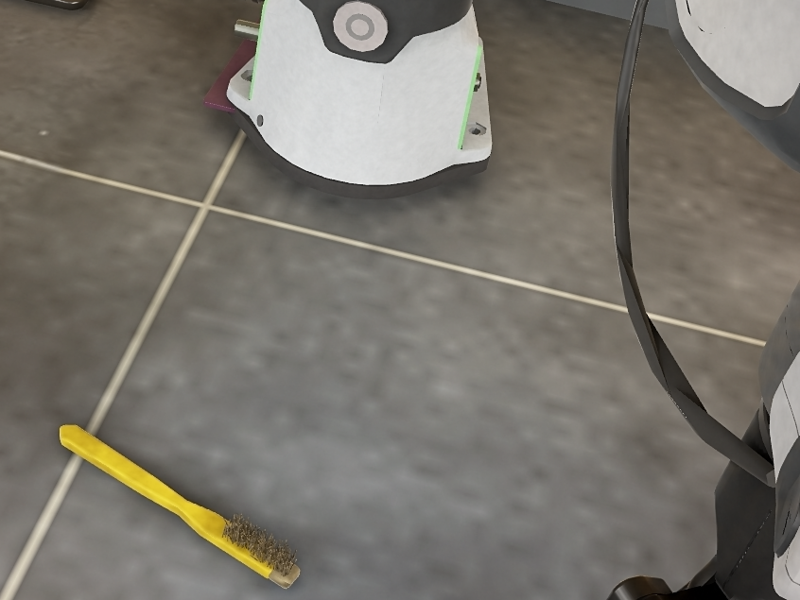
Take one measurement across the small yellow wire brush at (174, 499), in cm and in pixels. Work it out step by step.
True size ≈ 15.0 cm
Edge pixels: (59, 432), (299, 572)
Apparent size = sqrt((299 - 59)^2 + (572 - 432)^2) = 278 px
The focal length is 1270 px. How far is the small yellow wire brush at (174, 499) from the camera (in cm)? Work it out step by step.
Depth = focal length * true size / apparent size = 1270 * 15.0 / 278 = 68.5 cm
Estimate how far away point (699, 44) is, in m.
0.36
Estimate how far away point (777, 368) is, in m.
0.36
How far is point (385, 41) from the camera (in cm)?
77.2
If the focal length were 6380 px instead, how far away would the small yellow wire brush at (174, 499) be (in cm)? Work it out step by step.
Depth = focal length * true size / apparent size = 6380 * 15.0 / 278 = 344.2 cm
